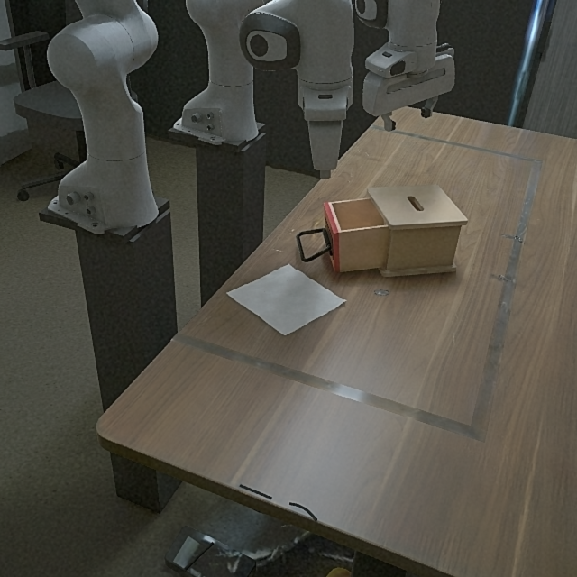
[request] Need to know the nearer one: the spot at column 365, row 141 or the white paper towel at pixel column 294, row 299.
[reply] The nearer one is the white paper towel at pixel column 294, row 299.
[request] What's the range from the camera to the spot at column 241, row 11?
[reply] Approximately 1.510 m.
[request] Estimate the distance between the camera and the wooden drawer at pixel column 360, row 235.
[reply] It's about 1.191 m away.
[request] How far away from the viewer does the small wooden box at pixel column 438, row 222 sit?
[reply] The small wooden box at pixel column 438, row 222 sits about 1.182 m away.
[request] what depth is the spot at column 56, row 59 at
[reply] The depth is 1.062 m.
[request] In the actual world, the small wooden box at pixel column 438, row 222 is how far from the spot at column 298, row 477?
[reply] About 0.560 m, straight-line.
